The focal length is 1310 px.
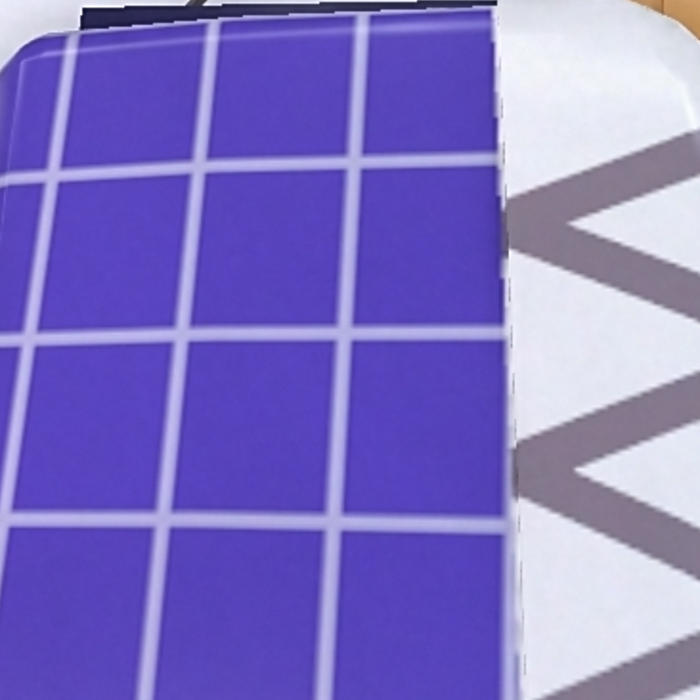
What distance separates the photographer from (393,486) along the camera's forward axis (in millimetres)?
70

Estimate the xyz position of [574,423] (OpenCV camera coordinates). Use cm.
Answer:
(1.2, 0.4, 7.0)

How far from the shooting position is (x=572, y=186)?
0.07m

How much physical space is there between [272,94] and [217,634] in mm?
33

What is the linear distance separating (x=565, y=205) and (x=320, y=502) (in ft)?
0.07

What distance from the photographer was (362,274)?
7.5 centimetres

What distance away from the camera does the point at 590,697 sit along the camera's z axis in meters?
0.07

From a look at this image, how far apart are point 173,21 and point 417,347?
31mm

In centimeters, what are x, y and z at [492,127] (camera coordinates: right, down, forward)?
(0.8, -1.3, 7.8)

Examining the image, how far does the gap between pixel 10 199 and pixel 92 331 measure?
11mm

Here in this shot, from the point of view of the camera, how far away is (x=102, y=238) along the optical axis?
3.11 inches

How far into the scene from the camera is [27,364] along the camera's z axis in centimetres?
7.7

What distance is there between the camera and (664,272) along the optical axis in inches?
2.85

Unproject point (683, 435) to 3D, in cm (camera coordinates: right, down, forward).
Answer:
(1.7, 0.4, 6.9)

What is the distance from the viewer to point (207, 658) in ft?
0.22

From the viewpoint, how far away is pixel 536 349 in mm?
71
